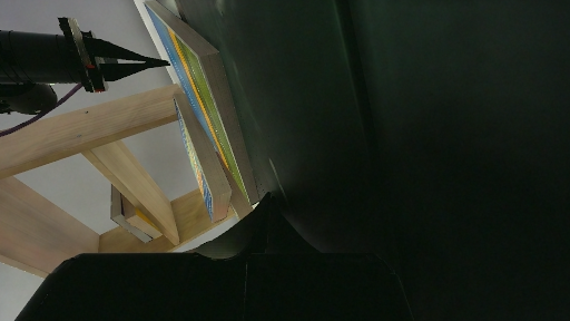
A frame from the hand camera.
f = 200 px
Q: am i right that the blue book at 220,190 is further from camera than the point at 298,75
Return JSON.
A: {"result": true}
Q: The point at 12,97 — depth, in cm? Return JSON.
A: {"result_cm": 25.5}
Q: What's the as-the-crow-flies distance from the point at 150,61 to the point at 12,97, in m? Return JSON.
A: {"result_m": 0.179}
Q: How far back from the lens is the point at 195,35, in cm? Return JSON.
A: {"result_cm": 12.1}
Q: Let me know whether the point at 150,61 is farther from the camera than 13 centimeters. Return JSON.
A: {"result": true}
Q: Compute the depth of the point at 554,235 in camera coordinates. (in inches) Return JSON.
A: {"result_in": 0.9}
